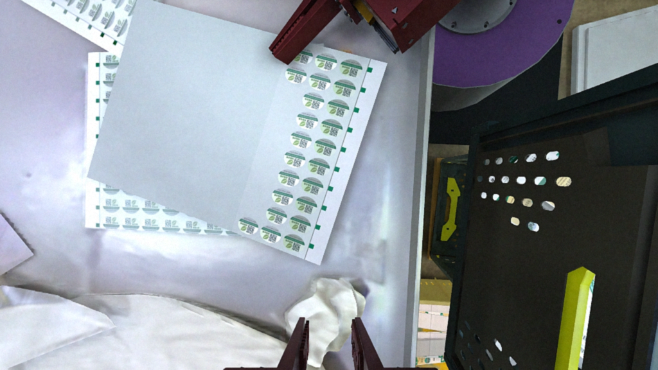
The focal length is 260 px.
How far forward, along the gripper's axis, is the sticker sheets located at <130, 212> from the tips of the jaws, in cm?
11.3cm forward.
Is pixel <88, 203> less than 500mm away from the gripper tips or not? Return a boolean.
True
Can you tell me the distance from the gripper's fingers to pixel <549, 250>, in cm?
The fingertips are 20.8cm from pixel <549, 250>.
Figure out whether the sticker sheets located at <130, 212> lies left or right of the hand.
Left.
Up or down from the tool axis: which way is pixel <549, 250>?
It's up.
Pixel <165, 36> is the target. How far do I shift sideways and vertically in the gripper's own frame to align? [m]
Move 0.182m to the left and 0.279m up.
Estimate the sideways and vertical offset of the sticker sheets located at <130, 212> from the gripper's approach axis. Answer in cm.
You'd move 23.1cm to the left and 8.5cm up.
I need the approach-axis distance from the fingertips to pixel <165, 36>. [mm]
Roughly 76mm ahead of the tips.
